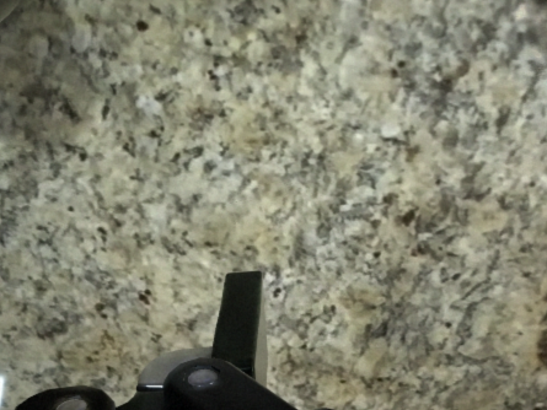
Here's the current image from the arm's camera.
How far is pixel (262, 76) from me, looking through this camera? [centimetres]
About 38.4 centimetres
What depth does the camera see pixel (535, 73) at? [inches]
About 15.0 inches
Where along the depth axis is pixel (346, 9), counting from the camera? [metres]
About 0.367 metres
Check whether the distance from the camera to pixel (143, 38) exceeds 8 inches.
Yes
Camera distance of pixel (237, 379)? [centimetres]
About 11.3 centimetres
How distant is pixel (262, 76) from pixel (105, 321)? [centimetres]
About 17.8 centimetres
